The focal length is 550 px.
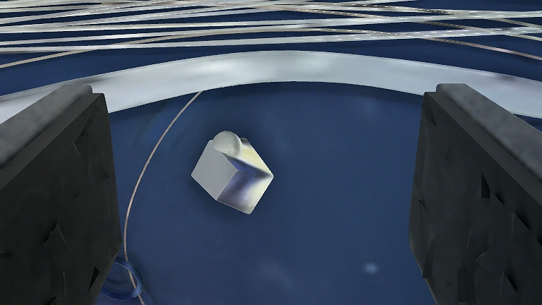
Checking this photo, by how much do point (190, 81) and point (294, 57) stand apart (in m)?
0.028

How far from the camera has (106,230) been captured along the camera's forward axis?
0.073 meters

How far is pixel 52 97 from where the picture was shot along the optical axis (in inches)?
2.70

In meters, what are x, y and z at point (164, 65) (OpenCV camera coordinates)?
(-0.028, -0.023, 0.145)

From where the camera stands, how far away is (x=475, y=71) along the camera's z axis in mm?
150

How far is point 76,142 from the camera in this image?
6.3 centimetres

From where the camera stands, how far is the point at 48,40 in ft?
0.491

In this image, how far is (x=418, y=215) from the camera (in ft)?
0.250

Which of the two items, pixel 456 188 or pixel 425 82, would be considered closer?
pixel 456 188

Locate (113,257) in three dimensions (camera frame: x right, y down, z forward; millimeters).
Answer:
(-22, 15, 77)

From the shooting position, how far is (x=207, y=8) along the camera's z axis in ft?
0.474

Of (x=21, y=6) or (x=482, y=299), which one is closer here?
(x=482, y=299)

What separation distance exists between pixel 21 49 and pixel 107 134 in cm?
9.1

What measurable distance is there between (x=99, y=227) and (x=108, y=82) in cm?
8.4

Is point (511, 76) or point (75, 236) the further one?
point (511, 76)

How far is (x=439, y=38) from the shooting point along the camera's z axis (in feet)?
0.494

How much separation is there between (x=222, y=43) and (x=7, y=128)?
0.096 meters

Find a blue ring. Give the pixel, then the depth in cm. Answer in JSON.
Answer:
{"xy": [125, 264], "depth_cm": 17.5}
